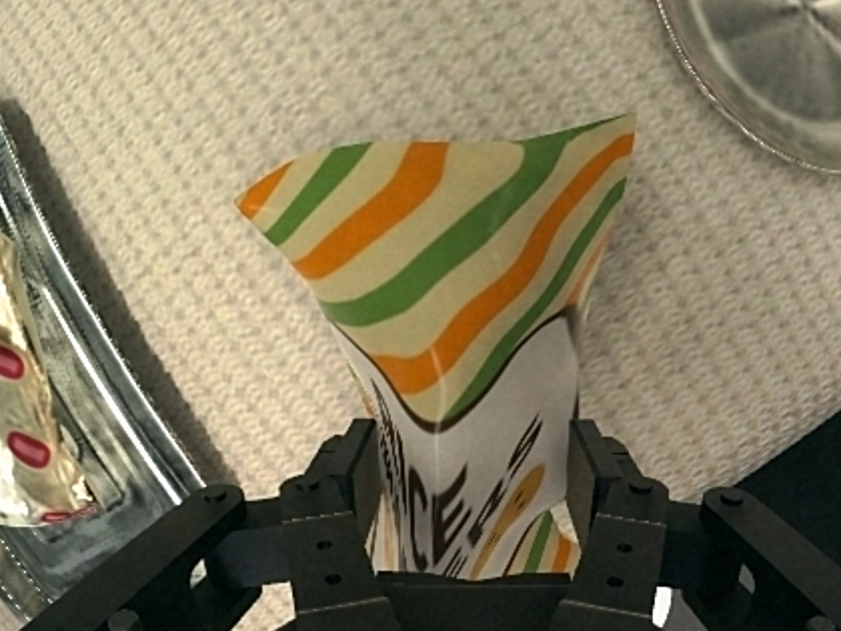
The wrapped snack at 15,429 sits on which side of the fingers, left or right? Answer in JSON.
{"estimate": "left"}
whats the distance to the silver plate at 807,41 from the gripper fingers
Use centimetres. Answer in JSON.
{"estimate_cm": 20.2}
Looking down the gripper's axis, how far ahead of the tips is the wrapped snack at 15,429 in centimetres? Answer in JSON.
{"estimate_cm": 2.9}
